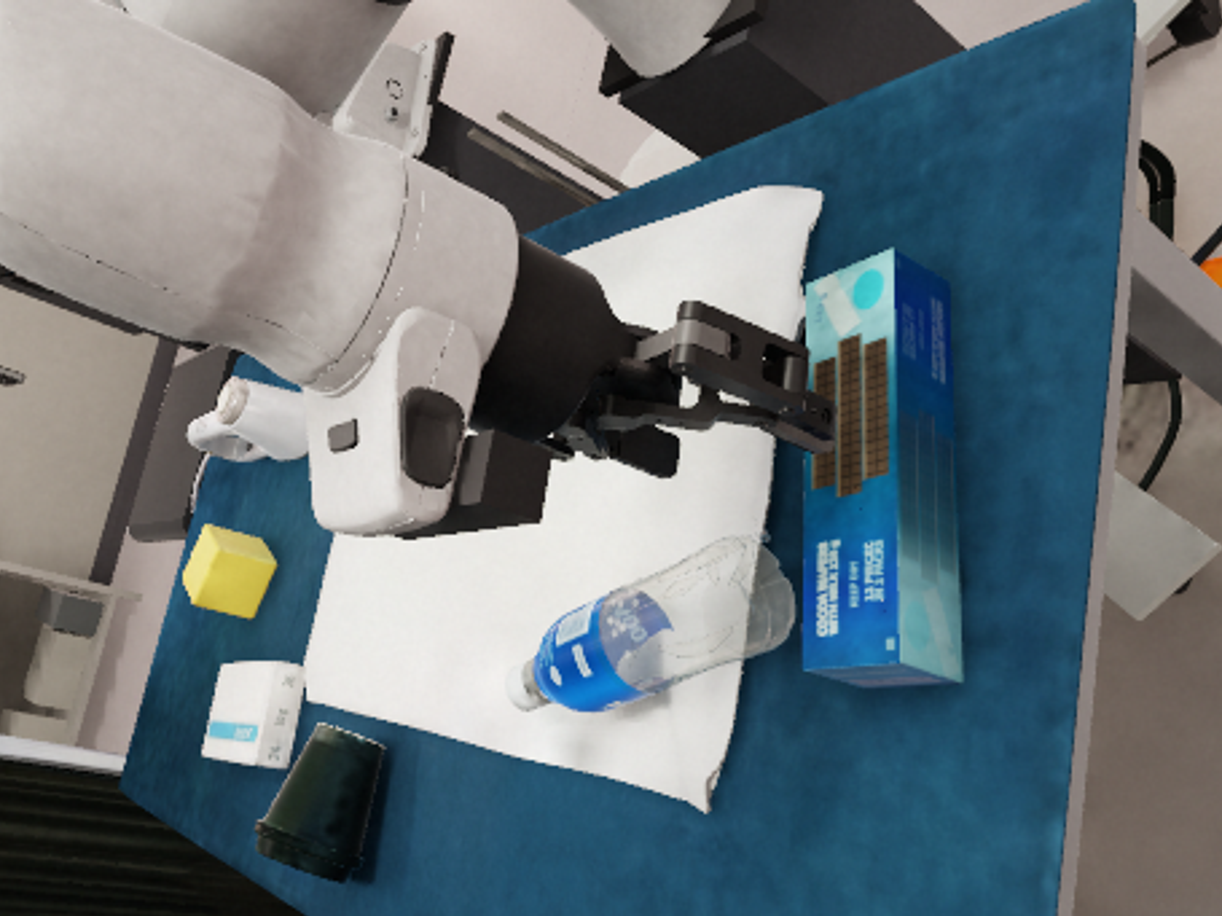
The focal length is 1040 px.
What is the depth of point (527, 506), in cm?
34.1
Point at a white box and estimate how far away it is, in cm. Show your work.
Pixel: (272, 702)
Edges: (244, 762), (265, 660)
Size in pixels = sqrt((265 - 244)**2 + (762 - 660)**2) = 104 px
Real size ~ 9.6 cm
Depth = focal length * real size / size in pixels = 1040 * 9.6 / 104 = 96.0 cm
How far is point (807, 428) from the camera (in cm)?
41.6
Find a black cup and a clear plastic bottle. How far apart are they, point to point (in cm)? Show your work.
Black cup: pixel (331, 772), depth ~ 80.5 cm
Clear plastic bottle: pixel (699, 632), depth ~ 53.5 cm
Gap across the image ~ 27.6 cm
Depth gap = 80.5 - 53.5 = 27.0 cm
Total distance = sqrt(gap across the image**2 + depth gap**2) = sqrt(27.6**2 + 27.0**2) = 38.6 cm
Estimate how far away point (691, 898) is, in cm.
56.1
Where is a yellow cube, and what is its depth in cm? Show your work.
Pixel: (232, 560)
Edges: (217, 612), (240, 532)
Size in pixels = sqrt((240 - 217)**2 + (612 - 532)**2) = 83 px
Real size ~ 9.4 cm
Depth = focal length * real size / size in pixels = 1040 * 9.4 / 83 = 117.8 cm
